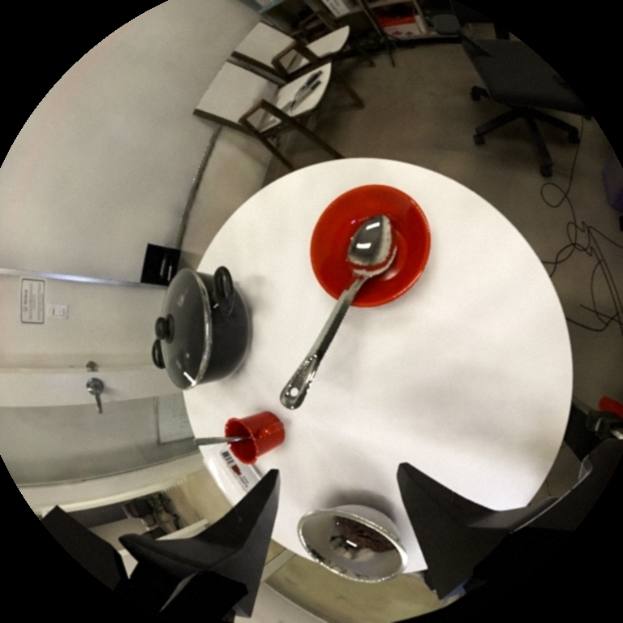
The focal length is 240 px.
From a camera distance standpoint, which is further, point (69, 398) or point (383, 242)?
point (69, 398)

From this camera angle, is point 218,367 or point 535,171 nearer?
point 218,367

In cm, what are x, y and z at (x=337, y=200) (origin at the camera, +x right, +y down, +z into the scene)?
(3.5, -15.4, 30.2)

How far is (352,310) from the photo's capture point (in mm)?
346

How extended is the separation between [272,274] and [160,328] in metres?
0.242

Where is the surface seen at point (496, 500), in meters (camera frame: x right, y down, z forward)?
(0.271, 0.278, 0.188)

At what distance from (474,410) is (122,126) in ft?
5.119

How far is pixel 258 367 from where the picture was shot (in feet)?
1.483

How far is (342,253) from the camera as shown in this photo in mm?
347

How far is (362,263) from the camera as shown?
31.9 cm

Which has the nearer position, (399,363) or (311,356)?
(311,356)

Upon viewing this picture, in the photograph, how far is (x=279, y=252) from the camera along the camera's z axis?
0.433 metres

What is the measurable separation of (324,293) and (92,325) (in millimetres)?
1192

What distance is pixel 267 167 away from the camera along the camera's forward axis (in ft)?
4.678

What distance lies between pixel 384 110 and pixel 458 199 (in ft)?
4.463

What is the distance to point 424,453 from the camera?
0.875 ft

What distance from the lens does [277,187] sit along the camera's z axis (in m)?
0.449
